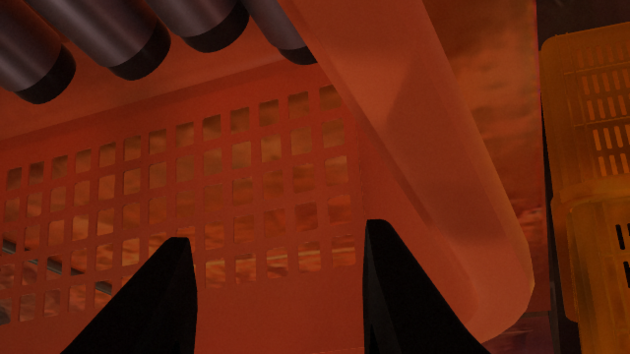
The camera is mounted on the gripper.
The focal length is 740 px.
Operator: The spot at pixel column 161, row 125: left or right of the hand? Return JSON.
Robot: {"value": "left"}
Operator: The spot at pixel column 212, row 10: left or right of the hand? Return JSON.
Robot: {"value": "left"}
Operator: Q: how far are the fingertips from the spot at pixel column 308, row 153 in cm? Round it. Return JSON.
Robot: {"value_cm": 11}
